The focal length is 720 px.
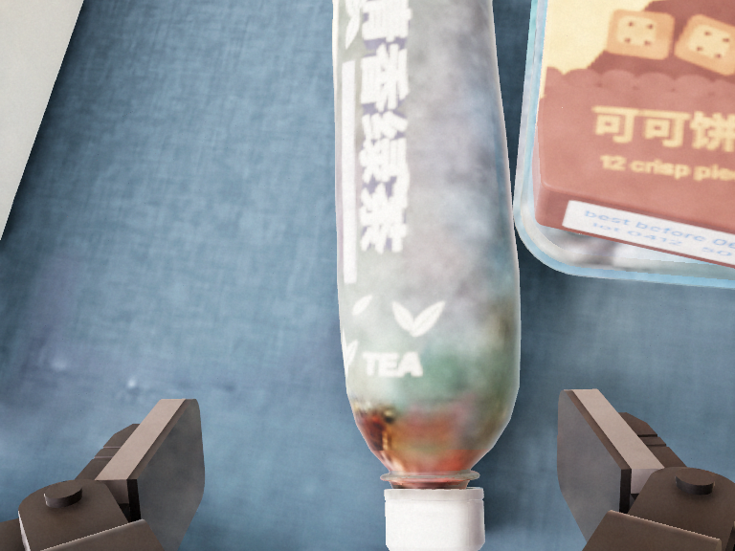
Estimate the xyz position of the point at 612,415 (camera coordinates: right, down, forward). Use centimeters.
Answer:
(4.4, 2.5, 12.8)

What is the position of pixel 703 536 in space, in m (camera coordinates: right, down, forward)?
(0.038, 0.029, 0.080)

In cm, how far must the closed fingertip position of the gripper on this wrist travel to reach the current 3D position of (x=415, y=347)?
6.2

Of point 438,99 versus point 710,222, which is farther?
point 438,99

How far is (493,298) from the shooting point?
21.3cm

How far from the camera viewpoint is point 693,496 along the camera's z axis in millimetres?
98

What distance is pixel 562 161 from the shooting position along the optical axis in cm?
18.0

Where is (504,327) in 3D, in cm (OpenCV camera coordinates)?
(4.1, 1.6, 21.4)

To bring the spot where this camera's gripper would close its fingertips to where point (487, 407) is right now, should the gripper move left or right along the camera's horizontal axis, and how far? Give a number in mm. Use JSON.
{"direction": "right", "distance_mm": 33}

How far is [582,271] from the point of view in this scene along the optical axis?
8.21 inches

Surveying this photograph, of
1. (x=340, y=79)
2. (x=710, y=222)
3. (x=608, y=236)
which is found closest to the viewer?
(x=710, y=222)

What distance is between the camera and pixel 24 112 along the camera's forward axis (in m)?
0.299

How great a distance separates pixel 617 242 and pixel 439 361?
0.198ft

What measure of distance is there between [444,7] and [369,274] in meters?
0.092

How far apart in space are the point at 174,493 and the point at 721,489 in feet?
0.292

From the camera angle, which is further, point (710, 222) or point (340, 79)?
point (340, 79)

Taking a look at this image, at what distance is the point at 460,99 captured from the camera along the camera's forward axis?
227 millimetres

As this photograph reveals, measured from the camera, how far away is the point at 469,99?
8.97 inches

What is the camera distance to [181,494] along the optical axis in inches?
5.23

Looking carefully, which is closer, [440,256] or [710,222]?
[710,222]

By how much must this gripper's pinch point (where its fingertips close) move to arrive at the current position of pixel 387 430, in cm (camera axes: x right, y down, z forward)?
(0.3, 1.3, 6.3)

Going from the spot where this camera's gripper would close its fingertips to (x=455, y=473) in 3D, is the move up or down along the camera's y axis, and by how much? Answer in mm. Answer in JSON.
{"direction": "down", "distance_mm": 26}

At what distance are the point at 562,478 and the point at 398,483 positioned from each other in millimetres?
81

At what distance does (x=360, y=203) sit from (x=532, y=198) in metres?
0.053

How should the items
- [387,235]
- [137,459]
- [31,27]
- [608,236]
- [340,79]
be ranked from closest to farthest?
[137,459]
[608,236]
[387,235]
[340,79]
[31,27]

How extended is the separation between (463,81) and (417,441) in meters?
0.113

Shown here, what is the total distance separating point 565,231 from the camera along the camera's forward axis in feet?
0.673
